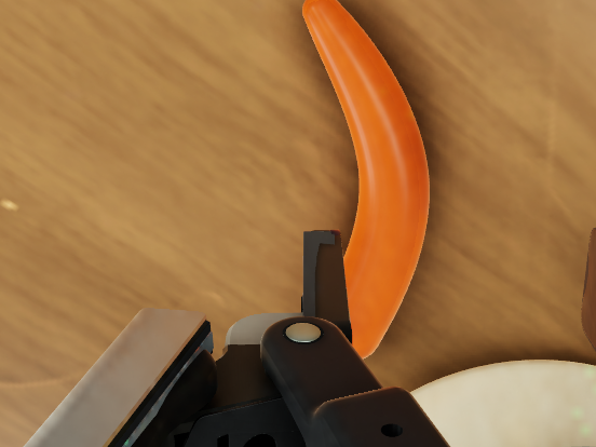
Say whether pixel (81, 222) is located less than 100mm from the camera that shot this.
no
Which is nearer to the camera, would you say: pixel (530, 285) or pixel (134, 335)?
Pixel (134, 335) is in front.
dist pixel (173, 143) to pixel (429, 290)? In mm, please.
My estimate is 72mm.
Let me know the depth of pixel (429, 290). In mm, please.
I'd estimate 227mm.
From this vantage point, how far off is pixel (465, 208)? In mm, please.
It's 218mm away.
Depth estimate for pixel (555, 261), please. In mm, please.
It's roughly 224mm from the lens.
